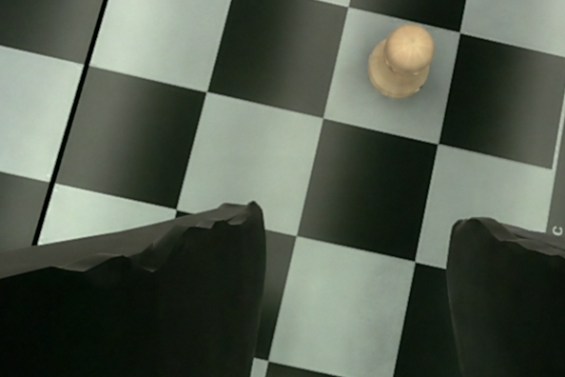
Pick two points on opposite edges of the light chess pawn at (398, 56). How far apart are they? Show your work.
Physical size: about 1.5 cm
Edge pixels: (382, 40), (424, 82)
Size in pixels = sqrt((424 - 382)^2 + (82 - 40)^2) = 59 px
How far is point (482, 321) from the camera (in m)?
0.07
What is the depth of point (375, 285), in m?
0.16
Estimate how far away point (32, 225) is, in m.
0.16
